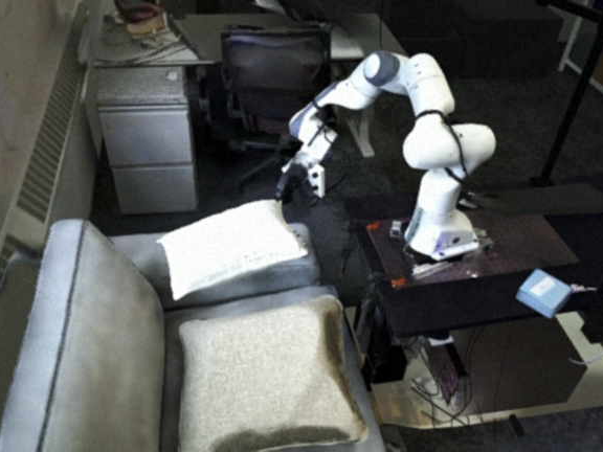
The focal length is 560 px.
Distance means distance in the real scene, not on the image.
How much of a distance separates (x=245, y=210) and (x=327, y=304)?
393mm

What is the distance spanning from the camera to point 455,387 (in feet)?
6.271

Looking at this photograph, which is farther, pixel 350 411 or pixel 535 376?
pixel 535 376

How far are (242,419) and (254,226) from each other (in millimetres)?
558

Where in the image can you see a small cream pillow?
[198,256]

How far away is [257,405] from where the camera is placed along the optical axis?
1489 mm

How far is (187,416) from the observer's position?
59.83 inches

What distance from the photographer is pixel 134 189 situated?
2.798 m

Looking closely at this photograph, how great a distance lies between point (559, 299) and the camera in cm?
153.8

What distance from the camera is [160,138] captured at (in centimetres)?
263.3

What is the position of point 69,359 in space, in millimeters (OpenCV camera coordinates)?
(-536, 309, 1328)

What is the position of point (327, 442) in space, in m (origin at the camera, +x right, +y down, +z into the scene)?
(0.069, 0.574, 1.485)

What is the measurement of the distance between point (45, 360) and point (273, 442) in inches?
23.25

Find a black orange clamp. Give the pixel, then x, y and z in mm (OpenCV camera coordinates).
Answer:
[399,279], at (283, 155, 1600)

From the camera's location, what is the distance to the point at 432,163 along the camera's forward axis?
1433mm

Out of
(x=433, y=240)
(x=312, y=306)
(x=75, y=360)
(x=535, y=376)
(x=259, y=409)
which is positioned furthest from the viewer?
(x=535, y=376)

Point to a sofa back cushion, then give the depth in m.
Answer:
[64, 401], 1.246 m

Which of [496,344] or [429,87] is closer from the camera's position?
[429,87]

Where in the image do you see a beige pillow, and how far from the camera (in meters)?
(299,391), 1.511 meters

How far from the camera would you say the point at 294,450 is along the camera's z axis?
157.0cm

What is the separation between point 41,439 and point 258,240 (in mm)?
767
